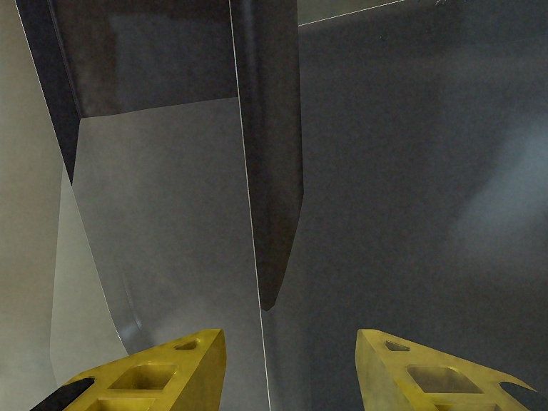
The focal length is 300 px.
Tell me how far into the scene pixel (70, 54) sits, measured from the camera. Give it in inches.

Looks like 9.6 inches.

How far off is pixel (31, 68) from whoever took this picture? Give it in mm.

Approximately 305 millimetres.

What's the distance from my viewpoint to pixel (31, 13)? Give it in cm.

25.0 centimetres from the camera.

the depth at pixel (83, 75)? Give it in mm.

Close to 234 millimetres.

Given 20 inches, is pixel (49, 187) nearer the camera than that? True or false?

True

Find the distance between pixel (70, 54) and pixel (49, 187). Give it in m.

roughly 0.160 metres

